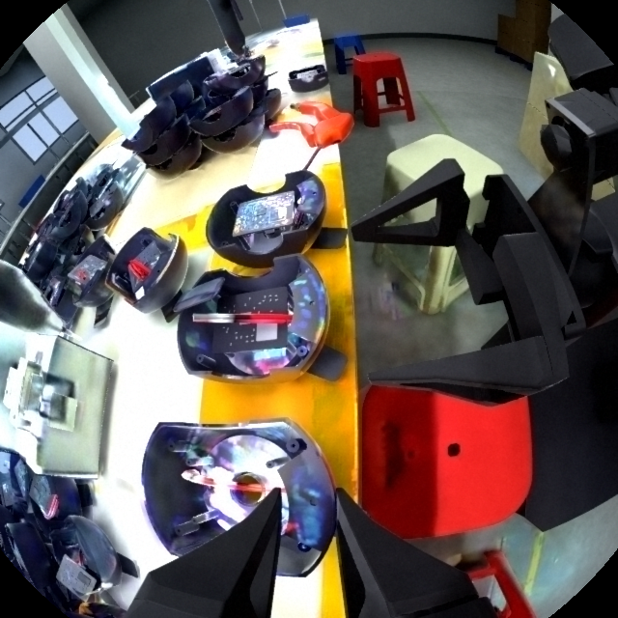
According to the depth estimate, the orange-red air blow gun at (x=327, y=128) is 26.8 cm from the camera.
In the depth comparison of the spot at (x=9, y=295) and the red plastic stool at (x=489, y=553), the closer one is the spot at (x=9, y=295).
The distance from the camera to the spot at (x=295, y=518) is 8.6 cm.
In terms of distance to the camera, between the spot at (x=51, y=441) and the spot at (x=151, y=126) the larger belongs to the spot at (x=151, y=126).
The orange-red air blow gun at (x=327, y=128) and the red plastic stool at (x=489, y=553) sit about 109.6 cm from each other.
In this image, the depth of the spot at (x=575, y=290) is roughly 9.1 cm.
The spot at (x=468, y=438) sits 30.1 cm from the camera.
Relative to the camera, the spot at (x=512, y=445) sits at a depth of 27.4 cm.
